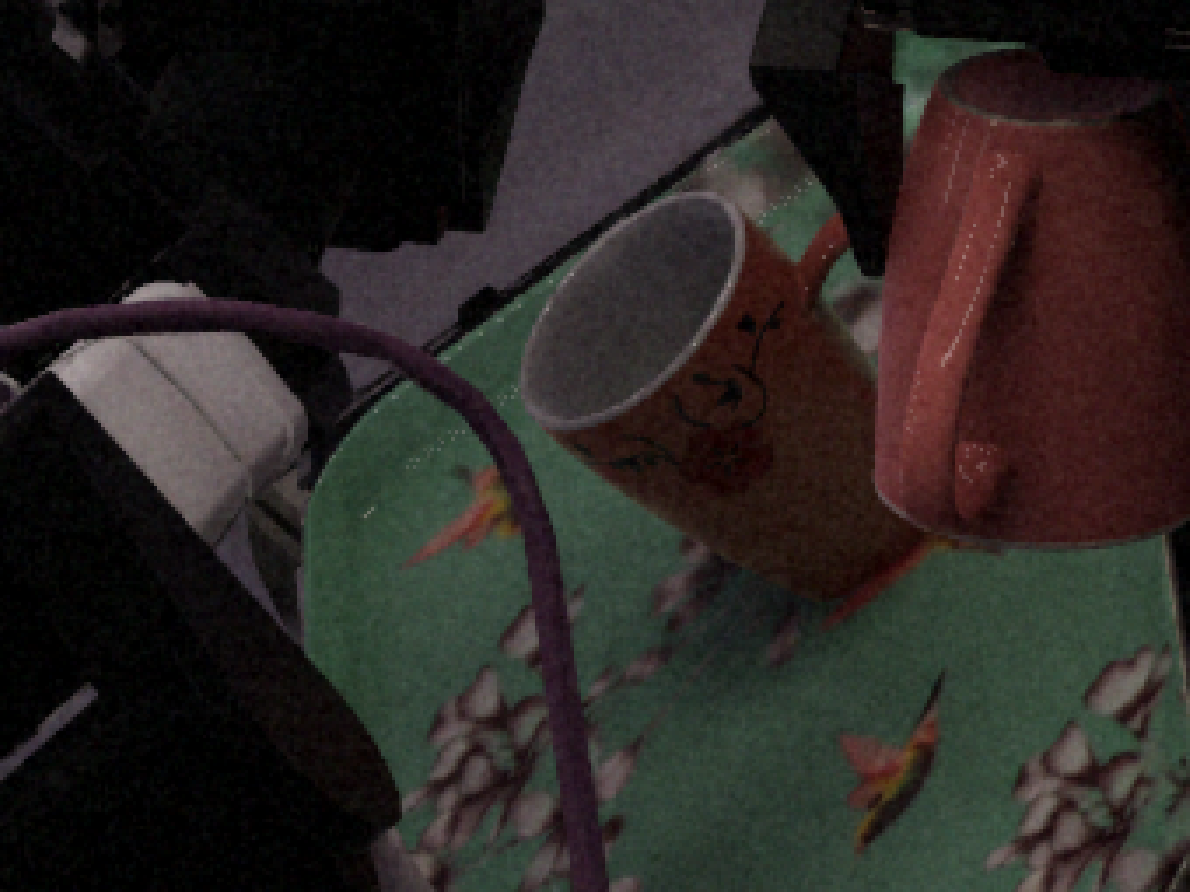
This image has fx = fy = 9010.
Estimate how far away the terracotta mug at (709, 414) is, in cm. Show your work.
True span ≈ 10.6 cm
Edge pixels: (655, 203), (749, 570)
Span in pixels = √((749 - 655)² + (570 - 203)²) = 379 px
Depth = focal length · true span / span in pixels = 9010 · 10.6 / 379 = 252.0 cm
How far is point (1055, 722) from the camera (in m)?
2.42
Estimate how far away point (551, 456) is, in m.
2.68
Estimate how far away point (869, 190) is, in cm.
216.1
